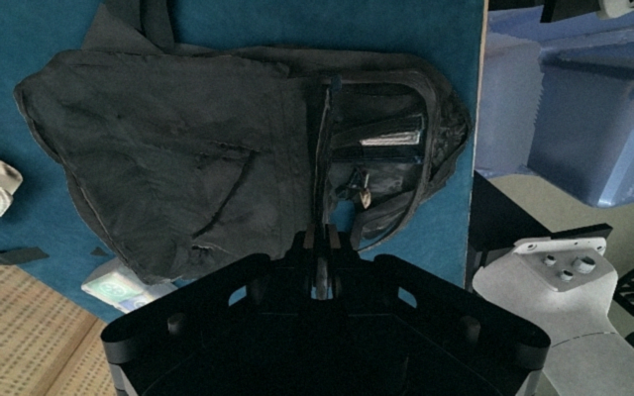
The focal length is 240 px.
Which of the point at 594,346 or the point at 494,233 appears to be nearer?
the point at 594,346

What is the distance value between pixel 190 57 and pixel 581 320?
572 mm

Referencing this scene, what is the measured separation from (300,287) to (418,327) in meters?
0.049

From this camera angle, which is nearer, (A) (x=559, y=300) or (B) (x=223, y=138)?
(B) (x=223, y=138)

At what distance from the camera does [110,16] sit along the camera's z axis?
216 millimetres

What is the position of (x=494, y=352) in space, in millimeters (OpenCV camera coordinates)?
(51, 45, 71)

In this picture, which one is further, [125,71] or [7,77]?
[7,77]

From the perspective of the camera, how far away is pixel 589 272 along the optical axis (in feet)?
1.270

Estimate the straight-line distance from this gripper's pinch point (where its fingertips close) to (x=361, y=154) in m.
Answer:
0.155

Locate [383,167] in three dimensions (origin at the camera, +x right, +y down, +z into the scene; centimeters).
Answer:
(8.7, -4.0, 32.0)

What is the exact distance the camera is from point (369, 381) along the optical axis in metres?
0.052

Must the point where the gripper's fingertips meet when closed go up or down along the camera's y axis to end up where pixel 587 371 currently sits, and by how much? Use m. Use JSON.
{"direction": "down", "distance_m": 0.191}

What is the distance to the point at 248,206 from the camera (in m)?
0.291

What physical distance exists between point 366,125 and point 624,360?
0.428m

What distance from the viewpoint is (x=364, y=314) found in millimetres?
68

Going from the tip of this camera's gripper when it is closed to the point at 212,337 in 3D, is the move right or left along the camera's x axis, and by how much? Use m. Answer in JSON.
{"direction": "left", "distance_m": 0.040}

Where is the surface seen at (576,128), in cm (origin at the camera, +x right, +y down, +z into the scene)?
(37.9, -10.2, 35.8)

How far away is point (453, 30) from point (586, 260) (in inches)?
16.80

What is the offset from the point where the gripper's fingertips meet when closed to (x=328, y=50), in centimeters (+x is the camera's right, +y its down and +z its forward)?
(0.8, -16.7, 7.9)

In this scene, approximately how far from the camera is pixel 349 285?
0.081 metres

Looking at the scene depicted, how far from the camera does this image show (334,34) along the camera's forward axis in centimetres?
24.2

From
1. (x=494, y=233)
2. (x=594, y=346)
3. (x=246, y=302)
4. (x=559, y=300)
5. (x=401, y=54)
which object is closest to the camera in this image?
(x=246, y=302)

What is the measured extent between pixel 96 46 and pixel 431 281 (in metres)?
0.322

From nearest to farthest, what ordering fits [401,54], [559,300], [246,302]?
[246,302] → [401,54] → [559,300]

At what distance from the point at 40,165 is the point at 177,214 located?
0.180 meters

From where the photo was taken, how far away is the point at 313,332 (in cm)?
7.0

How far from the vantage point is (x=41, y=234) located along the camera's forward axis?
362mm
